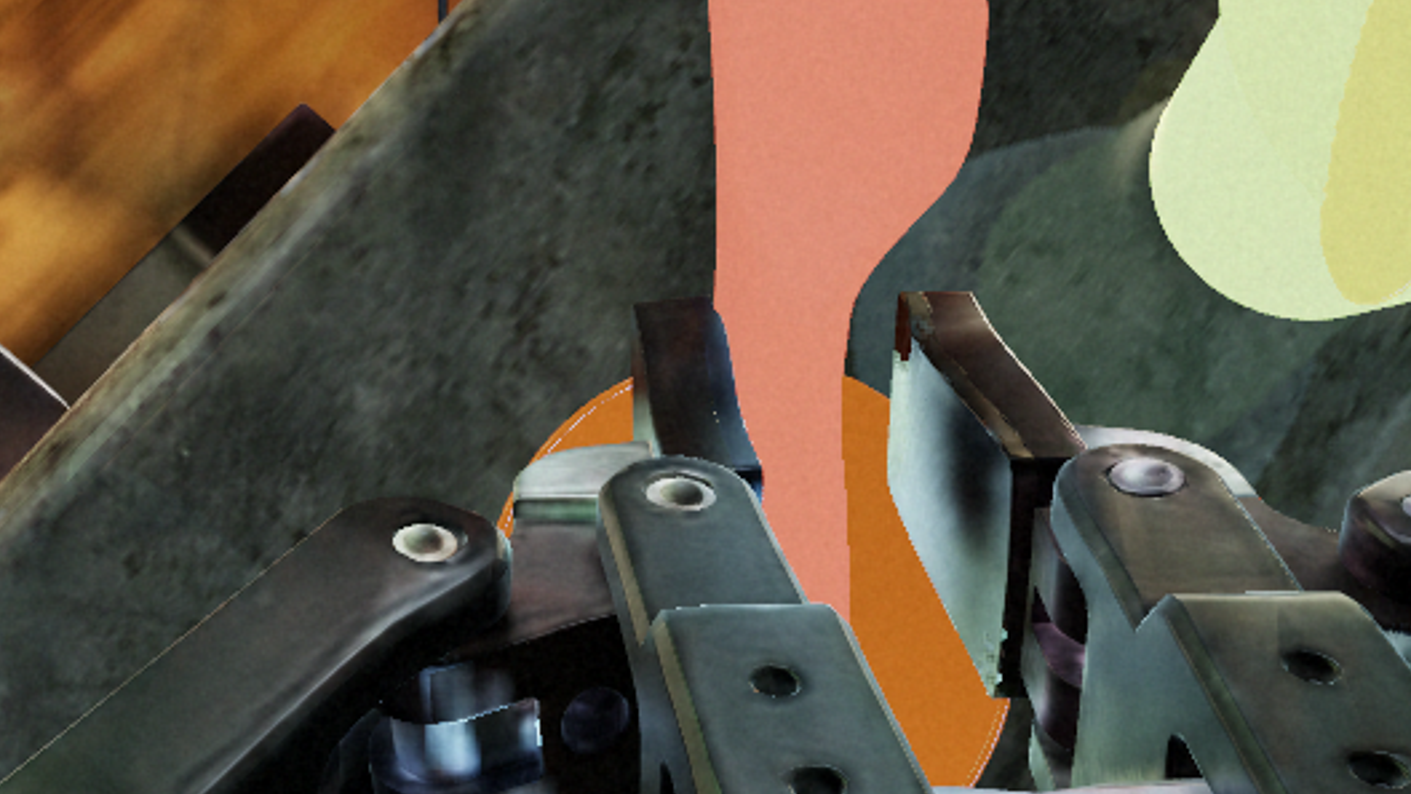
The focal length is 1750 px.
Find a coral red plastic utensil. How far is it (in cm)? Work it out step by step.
Location: (880, 126)
Edge pixels: (711, 19), (985, 1)
Size in the image = √((985 - 711)² + (19 - 1)²) = 275 px
True size ≈ 2.1 cm
Distance from the camera = focal length · true size / size in the image = 1750 · 2.1 / 275 = 13.4 cm
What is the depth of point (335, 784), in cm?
11.9
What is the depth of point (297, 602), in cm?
11.3
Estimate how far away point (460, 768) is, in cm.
12.2
